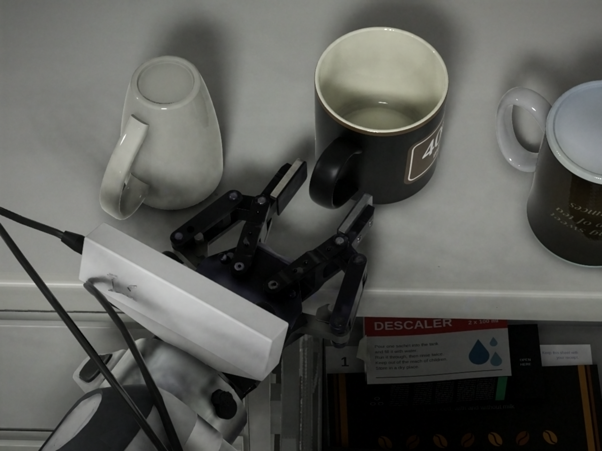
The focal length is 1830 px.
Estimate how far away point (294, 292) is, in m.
1.168
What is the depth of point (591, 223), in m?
1.216
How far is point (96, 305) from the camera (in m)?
1.271
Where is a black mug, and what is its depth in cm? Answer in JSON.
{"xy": [365, 146], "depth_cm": 122.6}
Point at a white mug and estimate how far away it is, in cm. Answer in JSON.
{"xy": [166, 122], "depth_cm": 121.1}
